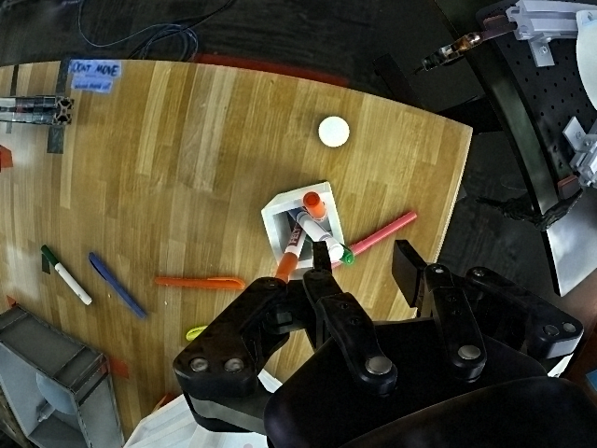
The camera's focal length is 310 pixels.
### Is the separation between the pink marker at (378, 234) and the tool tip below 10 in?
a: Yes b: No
a

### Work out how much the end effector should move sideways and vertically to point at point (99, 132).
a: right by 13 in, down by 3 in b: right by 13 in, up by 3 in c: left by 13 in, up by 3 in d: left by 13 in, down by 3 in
c

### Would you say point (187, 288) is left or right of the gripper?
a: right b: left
b

